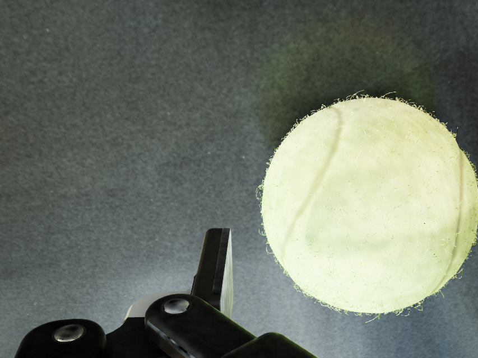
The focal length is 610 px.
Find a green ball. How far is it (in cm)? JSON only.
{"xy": [386, 210], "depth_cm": 16.2}
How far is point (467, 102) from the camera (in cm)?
21.4
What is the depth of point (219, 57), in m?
0.200
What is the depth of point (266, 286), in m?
0.263
